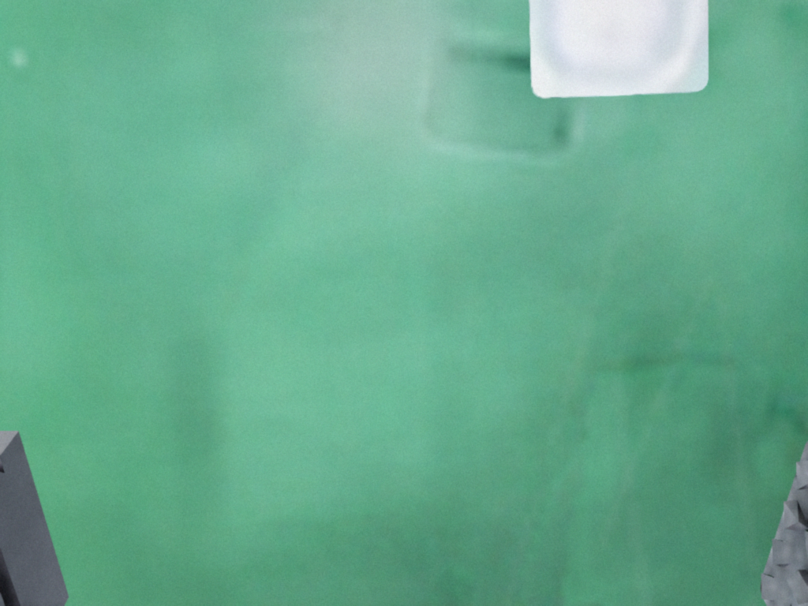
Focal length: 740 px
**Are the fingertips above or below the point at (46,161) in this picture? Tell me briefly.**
In the picture, the fingertips are below the point at (46,161).

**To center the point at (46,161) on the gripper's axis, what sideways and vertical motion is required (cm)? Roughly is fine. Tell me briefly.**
Just 7 cm left and 1 cm up.

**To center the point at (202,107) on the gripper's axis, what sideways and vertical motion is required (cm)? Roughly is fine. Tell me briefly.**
Just 4 cm left and 2 cm up.

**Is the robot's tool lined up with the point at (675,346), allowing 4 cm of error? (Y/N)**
N

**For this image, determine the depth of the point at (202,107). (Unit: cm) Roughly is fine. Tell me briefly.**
Estimated at 15 cm.

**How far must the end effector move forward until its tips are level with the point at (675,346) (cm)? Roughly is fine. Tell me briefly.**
Around 8 cm to go.

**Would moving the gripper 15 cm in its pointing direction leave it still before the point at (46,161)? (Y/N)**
N

